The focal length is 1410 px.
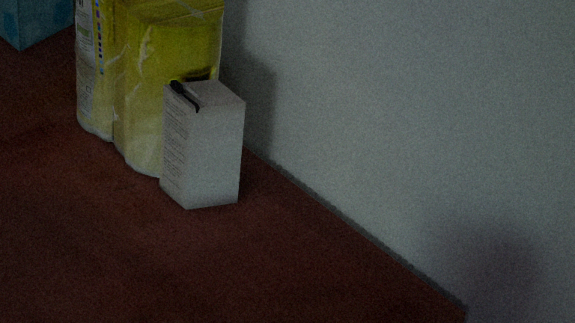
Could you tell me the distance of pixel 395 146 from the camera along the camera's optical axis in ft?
5.24

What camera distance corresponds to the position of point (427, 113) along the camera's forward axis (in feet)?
5.04

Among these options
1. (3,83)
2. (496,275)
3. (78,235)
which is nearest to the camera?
(496,275)

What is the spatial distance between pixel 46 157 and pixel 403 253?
18.28 inches

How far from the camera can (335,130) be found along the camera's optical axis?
167.8 cm

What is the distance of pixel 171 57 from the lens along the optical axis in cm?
163.8

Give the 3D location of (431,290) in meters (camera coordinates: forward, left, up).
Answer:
(1.604, -0.164, -0.147)

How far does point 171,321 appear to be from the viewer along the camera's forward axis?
1.53 meters

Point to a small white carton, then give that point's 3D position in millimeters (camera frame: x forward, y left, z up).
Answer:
(204, 181), at (1679, 98, -24)

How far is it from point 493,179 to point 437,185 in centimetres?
9.0

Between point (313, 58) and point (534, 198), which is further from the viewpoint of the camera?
point (313, 58)

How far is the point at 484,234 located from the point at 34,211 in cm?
53.4

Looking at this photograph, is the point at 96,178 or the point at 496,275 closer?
the point at 496,275

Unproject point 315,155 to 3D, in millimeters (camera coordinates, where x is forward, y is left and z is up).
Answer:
(1725, -34, 8)

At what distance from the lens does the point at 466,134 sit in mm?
1498

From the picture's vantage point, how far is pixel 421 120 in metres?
1.55

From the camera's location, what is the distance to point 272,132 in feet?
5.84

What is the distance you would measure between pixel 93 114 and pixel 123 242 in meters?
0.23
